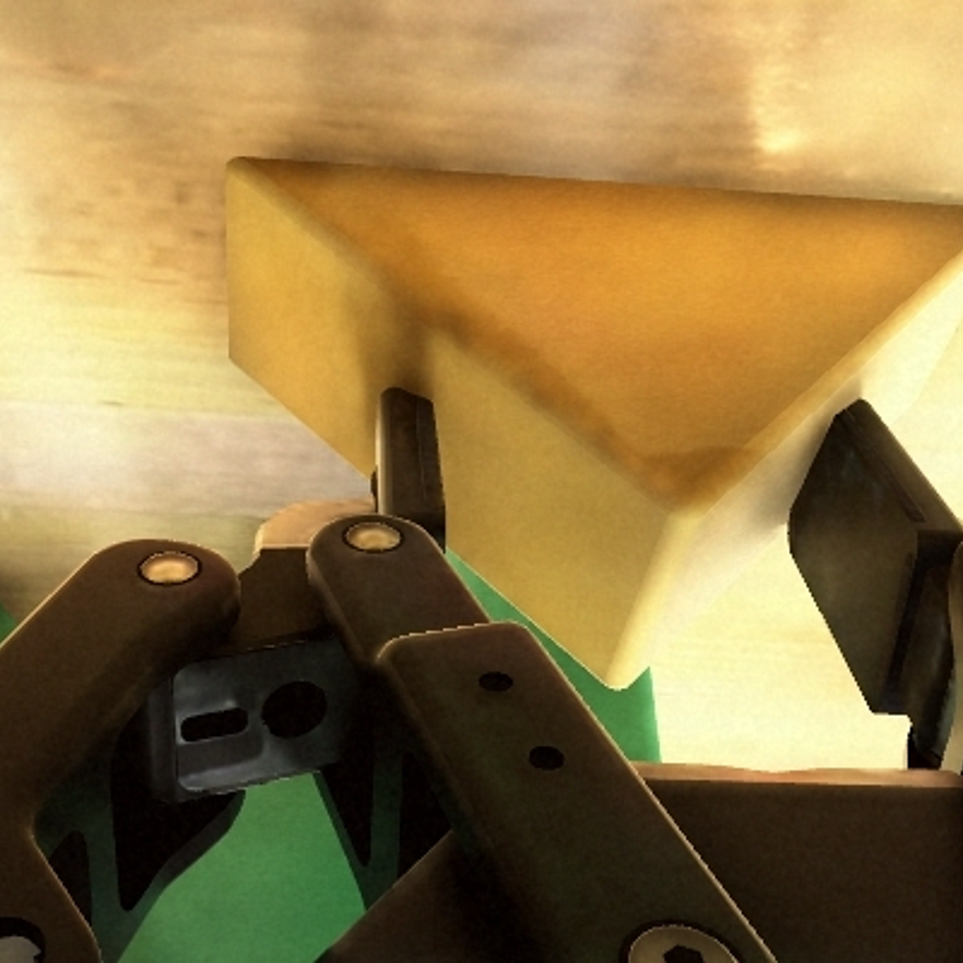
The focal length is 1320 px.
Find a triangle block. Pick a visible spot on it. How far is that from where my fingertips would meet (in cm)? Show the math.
Where the fingertips would meet: at (611, 451), depth ≈ 16.8 cm
Triangle block: at (656, 417), depth ≈ 13.8 cm
Ahead = object depth - fingertip depth = 13.8 - 16.8 = -3.0 cm
Right of the fingertips ≈ 0.0 cm
Down from the fingertips ≈ -0.3 cm
Straight-line distance = sqrt(ahead^2 + right^2 + down^2) = sqrt((-3.0)^2 + 0.0^2 + (-0.3)^2) = 3.0 cm
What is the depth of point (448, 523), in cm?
16.6
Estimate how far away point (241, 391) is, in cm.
19.4
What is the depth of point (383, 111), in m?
0.154
